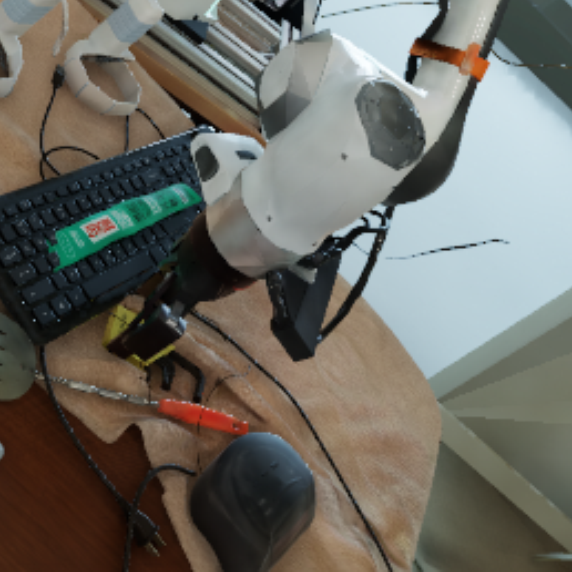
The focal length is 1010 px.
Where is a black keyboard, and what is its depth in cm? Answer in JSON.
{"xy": [9, 236], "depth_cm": 87.7}
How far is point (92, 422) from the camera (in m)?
0.871
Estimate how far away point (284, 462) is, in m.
0.939
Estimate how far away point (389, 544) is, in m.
1.046
